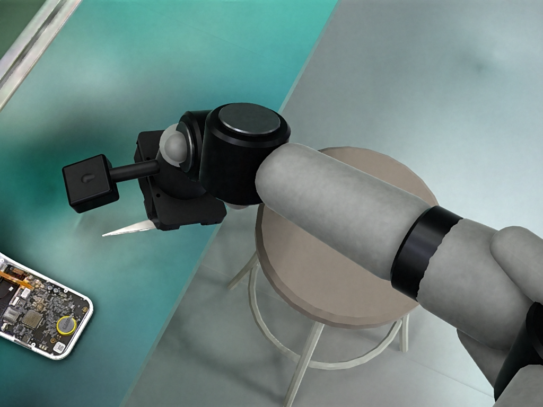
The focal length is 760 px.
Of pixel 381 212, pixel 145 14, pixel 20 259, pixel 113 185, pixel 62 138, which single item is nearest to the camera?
pixel 381 212

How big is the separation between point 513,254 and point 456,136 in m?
1.389

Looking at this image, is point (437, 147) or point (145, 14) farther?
point (437, 147)

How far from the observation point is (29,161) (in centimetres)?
89.3

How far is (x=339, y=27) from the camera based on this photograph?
1.913 metres

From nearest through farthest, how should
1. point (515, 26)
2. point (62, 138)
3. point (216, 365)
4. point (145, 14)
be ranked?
point (62, 138) < point (145, 14) < point (216, 365) < point (515, 26)

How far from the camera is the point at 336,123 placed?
1.792m

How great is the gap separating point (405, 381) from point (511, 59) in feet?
2.861

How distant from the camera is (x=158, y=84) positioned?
95.1cm

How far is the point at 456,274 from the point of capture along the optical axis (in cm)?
47.0

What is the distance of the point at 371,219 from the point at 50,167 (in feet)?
1.672

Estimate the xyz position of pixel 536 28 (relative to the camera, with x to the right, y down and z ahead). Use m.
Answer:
(0.680, -0.448, 1.955)

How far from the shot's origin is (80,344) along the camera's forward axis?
2.643 feet

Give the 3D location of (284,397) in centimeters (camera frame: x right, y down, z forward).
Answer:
(2.6, 38.5, 151.0)

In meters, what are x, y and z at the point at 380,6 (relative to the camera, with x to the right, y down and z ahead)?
(0.279, -0.505, 1.951)

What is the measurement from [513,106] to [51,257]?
52.49 inches

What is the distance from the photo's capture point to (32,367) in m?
0.792

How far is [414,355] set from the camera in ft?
5.134

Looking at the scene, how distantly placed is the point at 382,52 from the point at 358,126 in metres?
0.226

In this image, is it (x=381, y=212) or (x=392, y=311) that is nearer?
(x=381, y=212)

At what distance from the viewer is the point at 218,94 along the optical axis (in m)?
0.951

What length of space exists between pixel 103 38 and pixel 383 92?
0.991m

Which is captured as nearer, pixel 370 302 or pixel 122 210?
pixel 122 210
